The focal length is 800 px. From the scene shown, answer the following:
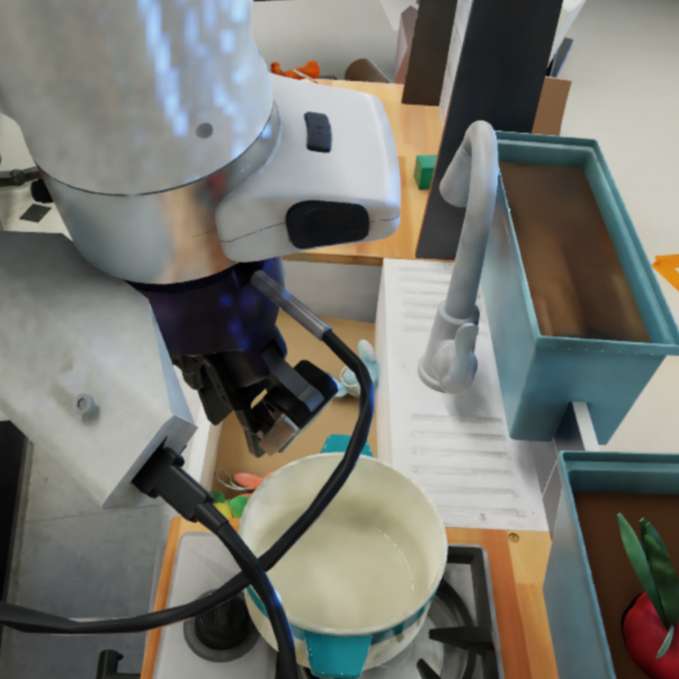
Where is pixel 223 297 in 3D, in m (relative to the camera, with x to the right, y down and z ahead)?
(-0.046, -0.017, 0.319)

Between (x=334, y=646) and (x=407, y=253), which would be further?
(x=407, y=253)

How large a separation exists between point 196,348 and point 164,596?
0.271 meters

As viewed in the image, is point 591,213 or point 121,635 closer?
point 591,213

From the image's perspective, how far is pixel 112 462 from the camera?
10.29 inches

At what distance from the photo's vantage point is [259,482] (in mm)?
704

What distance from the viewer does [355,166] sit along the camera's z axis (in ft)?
0.961

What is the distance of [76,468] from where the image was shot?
264mm

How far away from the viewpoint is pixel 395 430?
0.662 m

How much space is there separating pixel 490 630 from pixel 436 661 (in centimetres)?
4.0

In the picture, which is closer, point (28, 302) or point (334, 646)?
point (28, 302)

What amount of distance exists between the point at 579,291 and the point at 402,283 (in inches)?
9.84

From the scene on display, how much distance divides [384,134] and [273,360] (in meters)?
0.117

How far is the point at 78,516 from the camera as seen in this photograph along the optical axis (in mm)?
1250

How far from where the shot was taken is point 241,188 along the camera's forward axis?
0.274 m

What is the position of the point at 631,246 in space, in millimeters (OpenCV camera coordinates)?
(218, -70, 599)

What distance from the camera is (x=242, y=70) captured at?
0.257 meters
